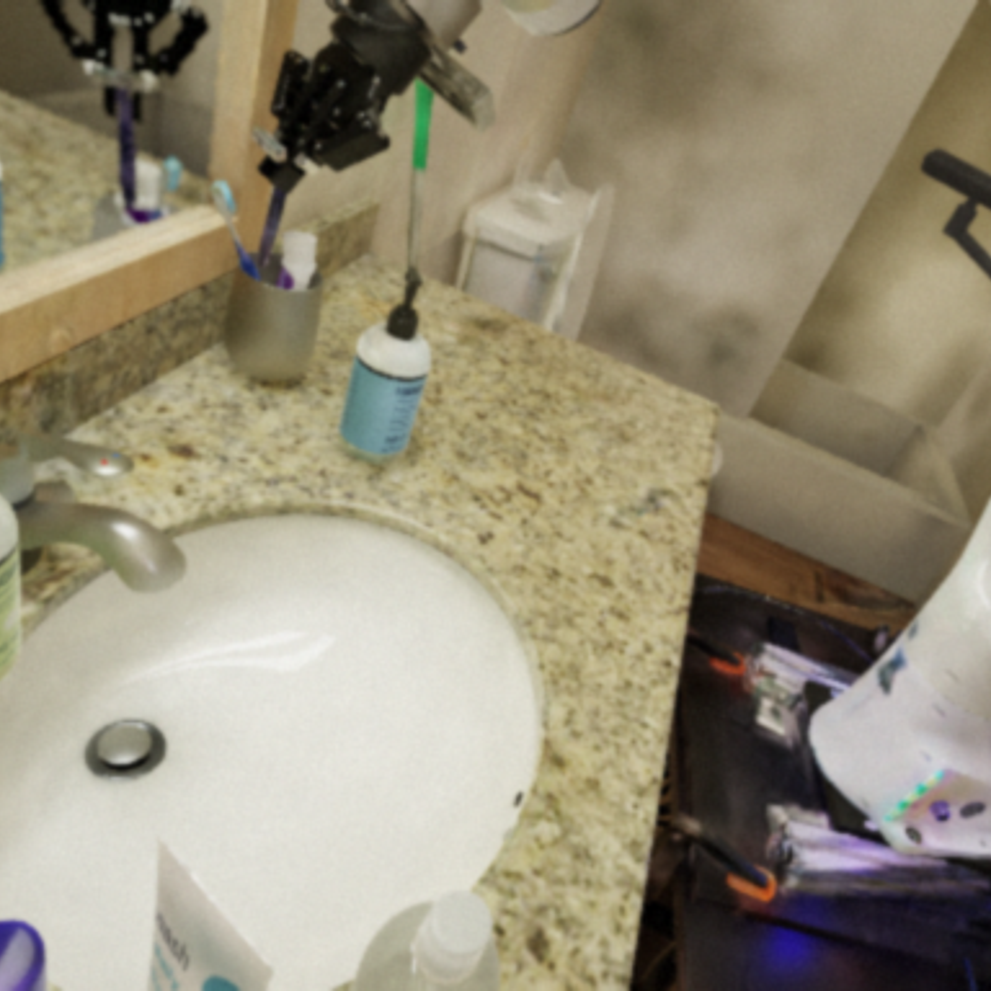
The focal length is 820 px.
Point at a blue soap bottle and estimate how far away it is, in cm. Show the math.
Position in the image: (383, 383)
Endpoints: (348, 385), (420, 403)
Span in the image = √((420 - 348)² + (403 - 385)²) = 74 px
True span ≈ 6.6 cm
Distance = focal length · true span / span in the image = 820 · 6.6 / 74 = 73.1 cm
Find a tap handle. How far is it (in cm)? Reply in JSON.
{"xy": [11, 481], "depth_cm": 51.4}
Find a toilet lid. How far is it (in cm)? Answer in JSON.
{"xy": [589, 225], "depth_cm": 180.3}
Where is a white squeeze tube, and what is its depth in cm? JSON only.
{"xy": [212, 961], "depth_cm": 27.4}
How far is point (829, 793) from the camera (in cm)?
75.0
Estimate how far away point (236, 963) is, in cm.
26.7
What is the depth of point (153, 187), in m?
0.678
